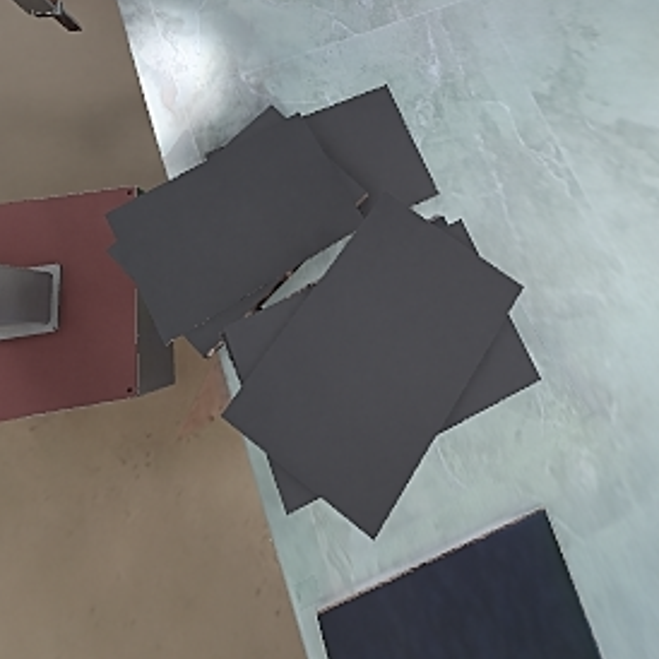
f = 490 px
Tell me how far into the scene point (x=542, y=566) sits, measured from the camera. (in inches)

35.2 in

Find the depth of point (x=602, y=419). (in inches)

34.6 in

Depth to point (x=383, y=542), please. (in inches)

36.3 in

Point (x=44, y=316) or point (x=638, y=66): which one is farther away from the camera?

point (x=44, y=316)

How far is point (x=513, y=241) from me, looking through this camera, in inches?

34.7 in

